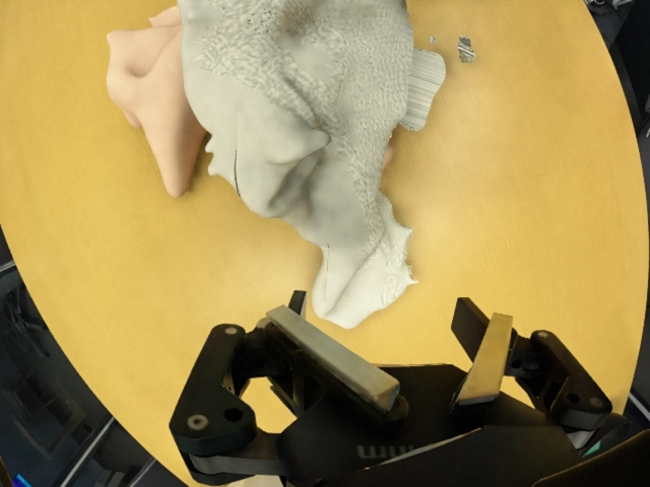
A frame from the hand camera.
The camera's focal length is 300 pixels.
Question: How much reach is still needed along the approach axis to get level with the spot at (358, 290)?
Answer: 7.4 cm

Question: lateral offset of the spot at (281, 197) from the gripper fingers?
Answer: left 5.7 cm

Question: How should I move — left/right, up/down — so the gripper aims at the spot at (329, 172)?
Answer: left 3.1 cm, up 7.3 cm

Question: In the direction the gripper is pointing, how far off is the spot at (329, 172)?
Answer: 2.1 cm

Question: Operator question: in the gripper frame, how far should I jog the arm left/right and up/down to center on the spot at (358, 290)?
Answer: left 0.8 cm, down 2.7 cm

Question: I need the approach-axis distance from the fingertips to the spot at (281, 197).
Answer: 0.5 cm

